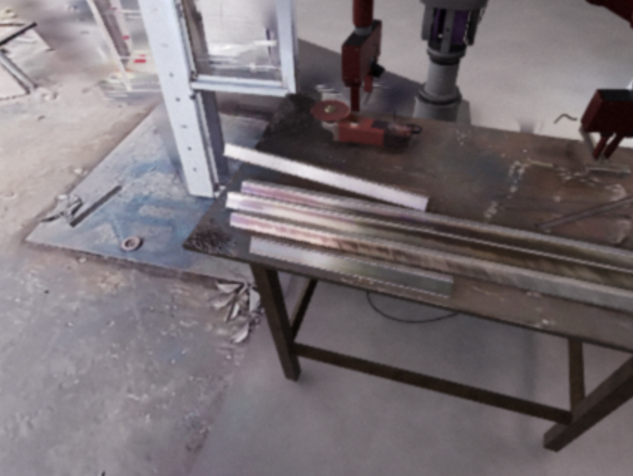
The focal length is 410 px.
Operator: Tell me the distance from the camera to the steel angle strip at 470,246.
Robot: 83.2 cm
Operator: Who's closer to the camera, the spot at pixel 439,107 or the spot at pixel 448,228?
Robot: The spot at pixel 448,228
Operator: Which of these is closer to the viewer: the spot at pixel 330,180 or the spot at pixel 204,210?
Robot: The spot at pixel 330,180
Operator: In this picture, how far from the camera is the spot at pixel 159,29?
Robot: 171.2 cm
Operator: Tell me the distance from the viewpoint to the spot at pixel 324,173.
Robot: 102.8 cm
